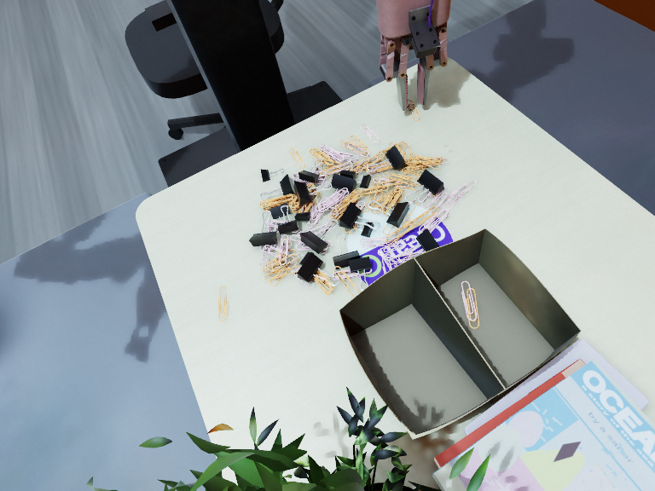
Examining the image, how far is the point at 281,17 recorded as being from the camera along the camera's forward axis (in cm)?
220.7

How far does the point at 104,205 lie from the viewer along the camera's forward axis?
1.70 m

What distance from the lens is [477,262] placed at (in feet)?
1.63

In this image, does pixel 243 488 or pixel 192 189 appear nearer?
pixel 243 488

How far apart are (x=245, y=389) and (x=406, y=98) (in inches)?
17.26

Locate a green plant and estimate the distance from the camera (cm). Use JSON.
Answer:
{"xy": [259, 470], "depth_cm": 13.8}

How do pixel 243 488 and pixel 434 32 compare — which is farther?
pixel 434 32

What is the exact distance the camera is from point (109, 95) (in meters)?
2.09

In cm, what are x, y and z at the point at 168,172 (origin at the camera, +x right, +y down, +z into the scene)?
(-45.9, -21.1, 126.6)

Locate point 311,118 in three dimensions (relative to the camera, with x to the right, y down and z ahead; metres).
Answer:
(-0.025, -0.198, 0.682)

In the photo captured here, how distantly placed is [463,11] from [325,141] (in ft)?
5.67

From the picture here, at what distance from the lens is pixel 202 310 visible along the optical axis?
1.741 feet

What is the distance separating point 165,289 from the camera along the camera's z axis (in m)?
0.56

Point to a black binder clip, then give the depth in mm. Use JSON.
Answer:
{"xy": [310, 264], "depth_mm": 521}

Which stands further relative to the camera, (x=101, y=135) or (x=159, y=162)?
(x=101, y=135)

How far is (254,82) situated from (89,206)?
116.6cm

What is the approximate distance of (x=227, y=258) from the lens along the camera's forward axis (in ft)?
1.86

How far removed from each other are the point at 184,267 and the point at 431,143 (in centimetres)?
37.5

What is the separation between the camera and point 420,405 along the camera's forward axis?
0.43m
